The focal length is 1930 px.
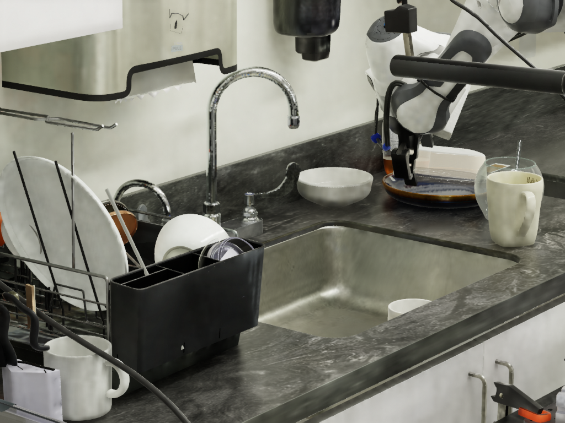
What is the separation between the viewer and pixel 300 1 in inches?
128.53

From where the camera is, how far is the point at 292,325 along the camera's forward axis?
3.23m

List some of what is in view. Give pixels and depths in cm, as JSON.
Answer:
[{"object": "utensil holder", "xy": [150, 336], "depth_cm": 244.9}, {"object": "faucet lever", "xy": [293, 179], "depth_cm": 328.6}, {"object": "cream mug", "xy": [515, 203], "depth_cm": 314.4}, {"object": "black dish rack", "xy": [84, 326], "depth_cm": 273.2}, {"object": "spout", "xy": [225, 79], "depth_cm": 310.8}, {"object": "small white bowl", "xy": [316, 184], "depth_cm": 336.8}]

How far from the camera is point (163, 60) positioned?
2810 millimetres

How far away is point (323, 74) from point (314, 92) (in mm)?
38

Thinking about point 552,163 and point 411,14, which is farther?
point 552,163

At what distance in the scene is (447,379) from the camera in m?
2.81

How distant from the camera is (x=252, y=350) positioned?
267.5 cm

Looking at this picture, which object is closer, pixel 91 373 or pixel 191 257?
pixel 91 373

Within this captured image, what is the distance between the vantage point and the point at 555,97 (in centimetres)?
418.5

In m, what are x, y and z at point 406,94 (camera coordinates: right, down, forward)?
(0.199, -0.188, 3.102)

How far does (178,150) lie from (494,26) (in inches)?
22.67

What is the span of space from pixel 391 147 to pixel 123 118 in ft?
2.37

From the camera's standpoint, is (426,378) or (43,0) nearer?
(43,0)

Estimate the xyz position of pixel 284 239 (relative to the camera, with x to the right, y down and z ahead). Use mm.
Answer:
(3, 48, 3247)

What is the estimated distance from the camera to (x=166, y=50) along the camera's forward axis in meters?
2.81

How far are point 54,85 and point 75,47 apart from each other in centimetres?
7.4

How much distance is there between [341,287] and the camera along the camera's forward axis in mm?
3357
